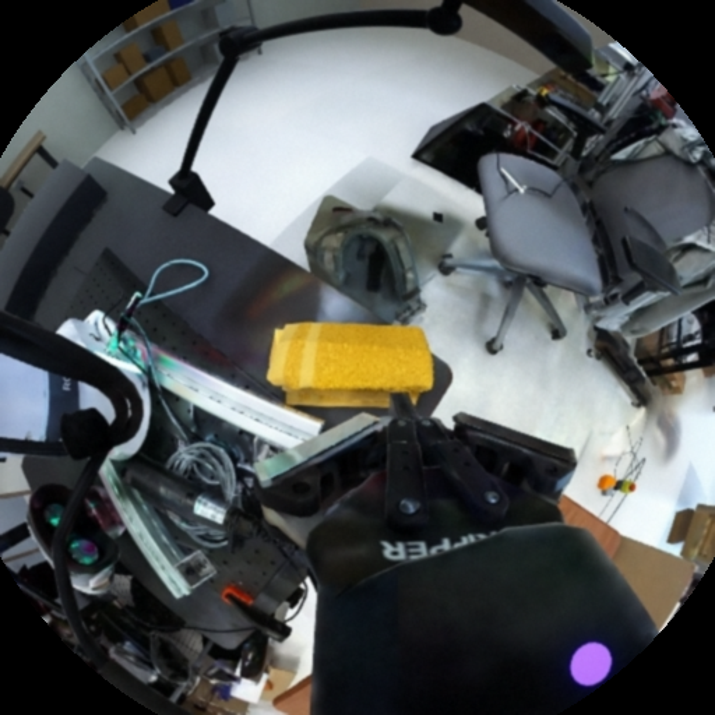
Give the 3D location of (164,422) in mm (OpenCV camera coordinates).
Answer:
(-264, 88, 315)

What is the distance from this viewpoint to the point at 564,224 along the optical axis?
0.585 meters

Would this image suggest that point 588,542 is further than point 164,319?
No

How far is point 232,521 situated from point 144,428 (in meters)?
0.149

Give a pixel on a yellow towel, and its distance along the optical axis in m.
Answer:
[362,365], 0.284 m

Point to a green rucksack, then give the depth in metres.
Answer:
(390, 271), 0.726 metres

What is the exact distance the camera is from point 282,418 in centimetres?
28.2

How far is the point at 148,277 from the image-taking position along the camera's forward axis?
36.7cm

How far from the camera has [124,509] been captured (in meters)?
0.257

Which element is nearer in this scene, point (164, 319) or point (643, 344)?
point (164, 319)

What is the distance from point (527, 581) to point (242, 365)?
363 millimetres

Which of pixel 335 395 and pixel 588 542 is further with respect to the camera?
pixel 335 395

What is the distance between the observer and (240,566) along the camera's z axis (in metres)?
0.282

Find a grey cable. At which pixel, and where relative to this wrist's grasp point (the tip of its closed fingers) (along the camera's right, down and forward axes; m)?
(229, 486), offset (-0.170, 0.117, 0.104)

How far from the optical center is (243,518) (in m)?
0.258

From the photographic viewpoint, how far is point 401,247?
0.668 metres

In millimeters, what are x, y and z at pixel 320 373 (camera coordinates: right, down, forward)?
(-36, 16, 275)

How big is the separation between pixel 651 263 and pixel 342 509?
2.111 feet

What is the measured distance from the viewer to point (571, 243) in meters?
0.569

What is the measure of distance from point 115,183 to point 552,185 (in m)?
1.227
